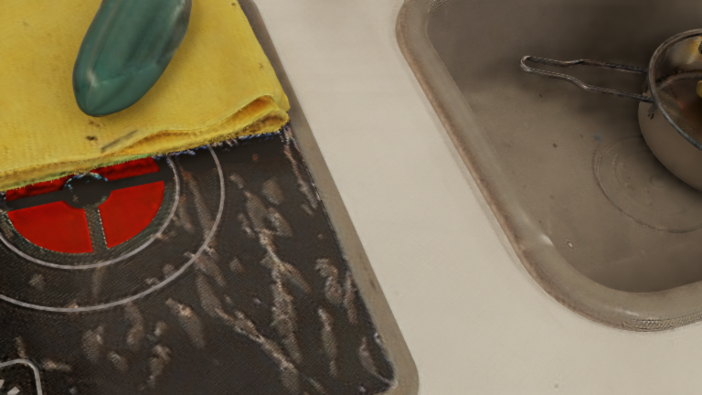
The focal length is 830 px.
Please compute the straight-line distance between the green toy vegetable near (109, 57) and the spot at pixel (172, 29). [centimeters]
3.0 cm
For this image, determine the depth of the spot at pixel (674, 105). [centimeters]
42.8 cm
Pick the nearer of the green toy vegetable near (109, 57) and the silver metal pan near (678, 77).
the green toy vegetable
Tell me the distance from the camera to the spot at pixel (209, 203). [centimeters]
27.7 cm
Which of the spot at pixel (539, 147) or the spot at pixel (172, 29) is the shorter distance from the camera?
the spot at pixel (172, 29)
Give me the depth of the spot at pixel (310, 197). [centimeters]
28.3 cm
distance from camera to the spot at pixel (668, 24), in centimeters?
43.2 cm
